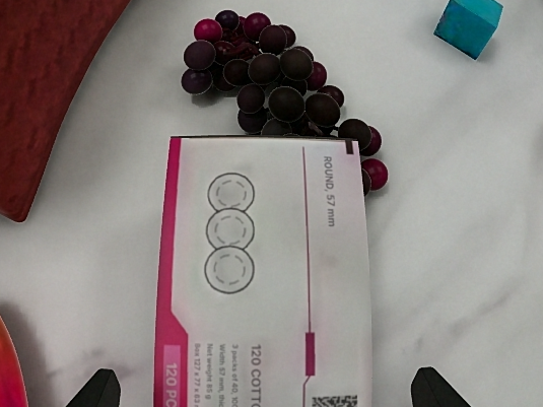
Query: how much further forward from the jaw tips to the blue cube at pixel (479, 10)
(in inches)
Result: 8.3 in
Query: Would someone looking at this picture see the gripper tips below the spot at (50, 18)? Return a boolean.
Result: True
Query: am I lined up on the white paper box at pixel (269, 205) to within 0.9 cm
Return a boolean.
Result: False
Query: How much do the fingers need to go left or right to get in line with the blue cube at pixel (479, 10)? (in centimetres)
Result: Right 16.3 cm
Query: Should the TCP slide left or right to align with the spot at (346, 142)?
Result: Right
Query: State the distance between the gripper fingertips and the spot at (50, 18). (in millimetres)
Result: 219 mm
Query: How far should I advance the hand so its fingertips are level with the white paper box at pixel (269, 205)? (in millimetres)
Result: 63 mm
